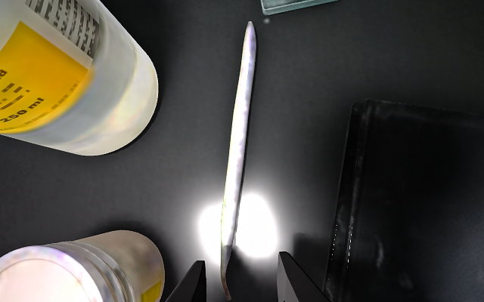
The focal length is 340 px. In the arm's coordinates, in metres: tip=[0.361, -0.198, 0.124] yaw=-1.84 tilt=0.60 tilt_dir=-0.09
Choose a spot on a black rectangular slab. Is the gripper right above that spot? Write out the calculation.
Black rectangular slab: at (330, 286)
Spot straight below the gripper: (250, 255)
Gap right in the image ≈ 0.033 m
Gap up in the image ≈ -0.010 m
Image right, in the arm's axes = (cos(yaw), sin(yaw)) = (cos(-1.84), sin(-1.84)) = (-0.266, -0.964)
Image up, in the arm's axes = (-sin(yaw), cos(yaw)) = (0.964, -0.266)
Move = gap right * image right + gap up * image up = 0.033 * (-0.266, -0.964) + (-0.010) * (0.964, -0.266) = (-0.018, -0.029) m
Goal = tip + move = (0.361, -0.198) + (-0.018, -0.029) = (0.343, -0.227) m
Length of the move = sqrt((-0.018)^2 + (-0.029)^2) = 0.034 m
Lined up (within 0.02 m)? 0.034 >= 0.02, so no
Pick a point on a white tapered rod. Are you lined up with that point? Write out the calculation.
White tapered rod: at (234, 153)
Spot straight below the gripper: (250, 255)
Gap right in the image ≈ -0.006 m
Gap up in the image ≈ 0.044 m
Image right, in the arm's axes = (cos(yaw), sin(yaw)) = (cos(-1.84), sin(-1.84)) = (-0.266, -0.964)
Image up, in the arm's axes = (-sin(yaw), cos(yaw)) = (0.964, -0.266)
Move = gap right * image right + gap up * image up = -0.006 * (-0.266, -0.964) + 0.044 * (0.964, -0.266) = (0.044, -0.006) m
Goal = tip + move = (0.361, -0.198) + (0.044, -0.006) = (0.405, -0.204) m
Length of the move = sqrt(0.044^2 + (-0.006)^2) = 0.044 m
Lined up (within 0.02 m)? 0.044 >= 0.02, so no
